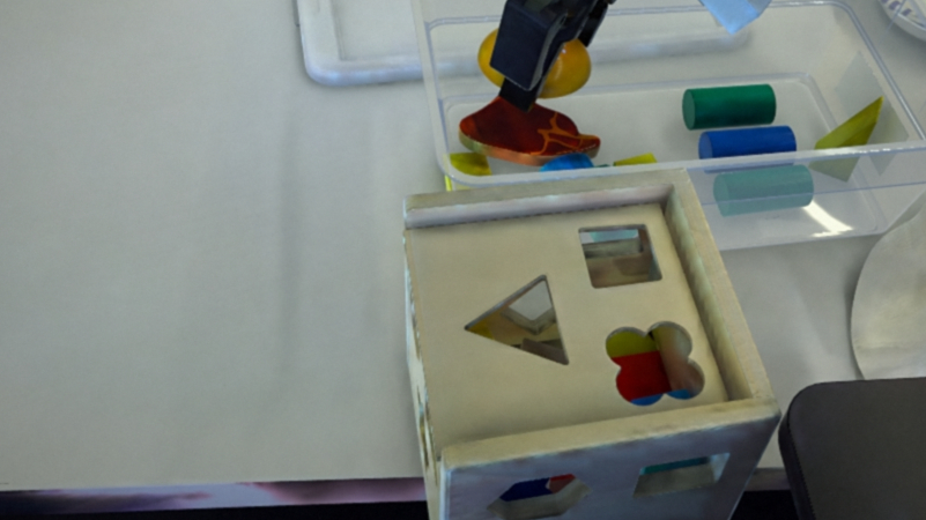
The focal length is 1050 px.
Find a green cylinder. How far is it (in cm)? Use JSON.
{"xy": [761, 101], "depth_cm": 72.9}
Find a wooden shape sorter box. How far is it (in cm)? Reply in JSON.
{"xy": [680, 292], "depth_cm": 48.6}
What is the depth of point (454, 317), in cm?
46.4
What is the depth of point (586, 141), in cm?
70.4
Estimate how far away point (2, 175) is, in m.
0.655
